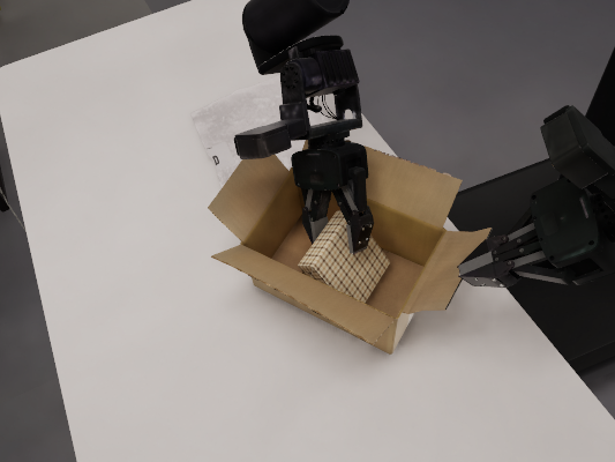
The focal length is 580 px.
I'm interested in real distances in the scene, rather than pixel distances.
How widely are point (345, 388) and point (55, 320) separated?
1.378 ft

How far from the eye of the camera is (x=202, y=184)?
94.1cm

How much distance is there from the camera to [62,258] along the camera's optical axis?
0.87 metres

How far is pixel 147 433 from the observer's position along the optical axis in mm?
705

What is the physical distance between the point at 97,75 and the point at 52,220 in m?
0.36

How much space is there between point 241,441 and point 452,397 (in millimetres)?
261

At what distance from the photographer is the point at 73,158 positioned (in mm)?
998

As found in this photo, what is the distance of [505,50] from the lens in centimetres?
233.3

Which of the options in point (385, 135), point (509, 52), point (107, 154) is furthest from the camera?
point (509, 52)

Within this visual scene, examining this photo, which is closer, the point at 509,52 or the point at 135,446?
the point at 135,446

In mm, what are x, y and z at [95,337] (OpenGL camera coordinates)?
(-294, -148, -788)

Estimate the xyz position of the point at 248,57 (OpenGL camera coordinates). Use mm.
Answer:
(-116, 341, -1129)

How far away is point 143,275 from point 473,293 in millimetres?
469

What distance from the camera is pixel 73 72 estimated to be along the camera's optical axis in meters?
1.14

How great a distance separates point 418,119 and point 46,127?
4.636 feet

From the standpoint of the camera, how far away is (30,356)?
1645 millimetres

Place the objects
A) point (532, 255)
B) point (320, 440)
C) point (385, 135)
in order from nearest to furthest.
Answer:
point (532, 255) < point (320, 440) < point (385, 135)

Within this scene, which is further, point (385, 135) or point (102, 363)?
point (385, 135)

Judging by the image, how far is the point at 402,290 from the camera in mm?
792

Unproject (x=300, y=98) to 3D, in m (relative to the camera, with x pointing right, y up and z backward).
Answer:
(-0.008, 0.151, -0.660)

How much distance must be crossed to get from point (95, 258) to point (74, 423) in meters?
0.25

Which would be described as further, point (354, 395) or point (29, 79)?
point (29, 79)

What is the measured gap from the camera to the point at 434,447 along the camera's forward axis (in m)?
0.68
